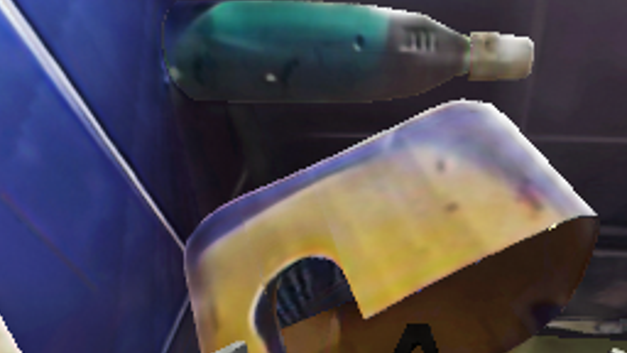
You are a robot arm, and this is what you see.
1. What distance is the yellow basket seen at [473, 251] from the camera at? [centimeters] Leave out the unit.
16.7
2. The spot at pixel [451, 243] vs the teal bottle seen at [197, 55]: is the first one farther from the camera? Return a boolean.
False
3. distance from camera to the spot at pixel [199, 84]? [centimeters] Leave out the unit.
40.2
